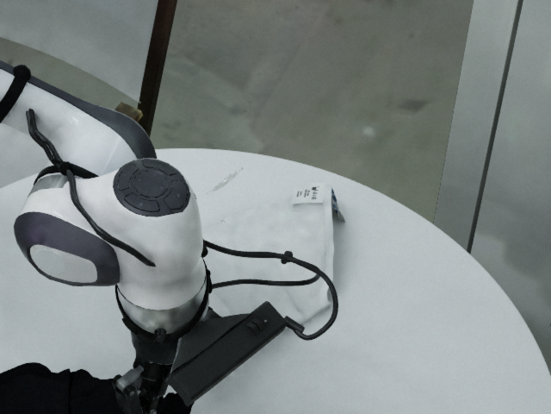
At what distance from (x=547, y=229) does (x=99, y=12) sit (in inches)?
31.11

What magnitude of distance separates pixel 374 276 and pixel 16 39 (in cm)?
90.0

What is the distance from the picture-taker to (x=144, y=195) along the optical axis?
4.785ft

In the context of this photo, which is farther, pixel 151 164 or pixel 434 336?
pixel 434 336

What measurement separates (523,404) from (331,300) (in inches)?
10.87

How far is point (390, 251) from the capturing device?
2.092m

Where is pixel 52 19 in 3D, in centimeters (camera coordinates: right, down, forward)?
(-36.5, -30.6, 262.7)

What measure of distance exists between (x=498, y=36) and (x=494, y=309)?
413mm

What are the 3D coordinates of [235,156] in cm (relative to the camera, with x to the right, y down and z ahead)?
(-5.5, -6.9, 220.0)

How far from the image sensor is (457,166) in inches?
95.46

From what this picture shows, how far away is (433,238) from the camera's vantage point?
6.925 feet

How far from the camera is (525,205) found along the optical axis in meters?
2.406

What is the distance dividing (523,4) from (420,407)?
0.590 m

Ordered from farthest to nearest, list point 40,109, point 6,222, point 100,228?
point 6,222 > point 40,109 > point 100,228

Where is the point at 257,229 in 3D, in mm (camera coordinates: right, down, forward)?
(-22, 29, 2034)

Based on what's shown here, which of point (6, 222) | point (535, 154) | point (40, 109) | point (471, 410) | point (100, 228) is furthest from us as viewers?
point (535, 154)

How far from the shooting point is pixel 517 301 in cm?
254.9

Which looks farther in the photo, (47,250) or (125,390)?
(125,390)

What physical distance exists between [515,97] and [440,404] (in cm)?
54.6

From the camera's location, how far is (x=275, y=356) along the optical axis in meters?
1.967

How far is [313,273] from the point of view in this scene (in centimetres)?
200.4

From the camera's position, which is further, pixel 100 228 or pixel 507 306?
pixel 507 306

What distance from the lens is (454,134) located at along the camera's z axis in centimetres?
238.6
